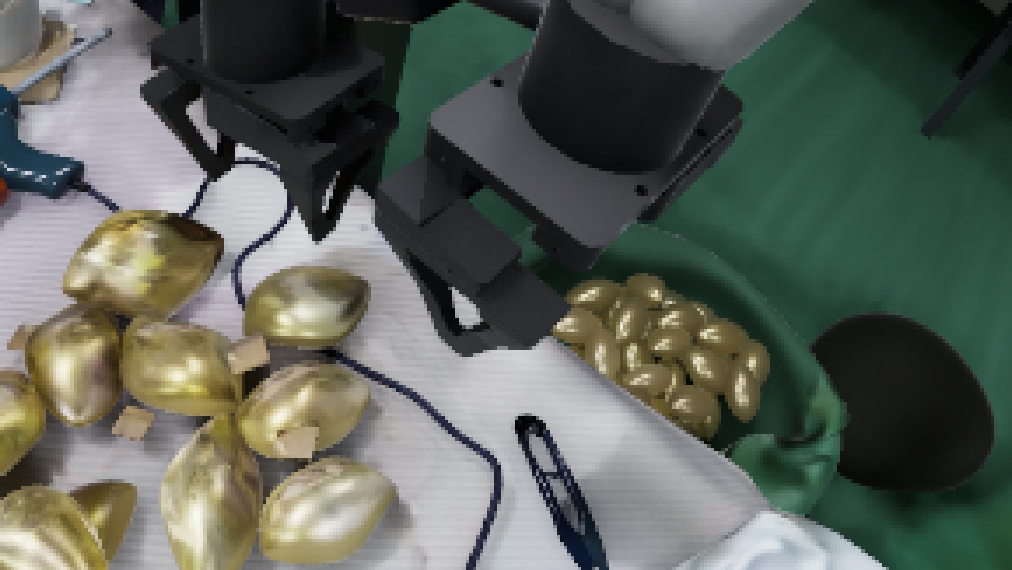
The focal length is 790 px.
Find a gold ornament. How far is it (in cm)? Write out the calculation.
Position in the image: (313, 312)
Edges: (249, 297), (364, 316)
Size in the image = sqrt((364 - 249)^2 + (316 - 297)^2) = 117 px
True size: about 7.4 cm
Depth = focal length * true size / size in the image = 790 * 7.4 / 117 = 50.0 cm
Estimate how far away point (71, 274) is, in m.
0.417
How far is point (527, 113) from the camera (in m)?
0.231
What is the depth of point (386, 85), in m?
0.931
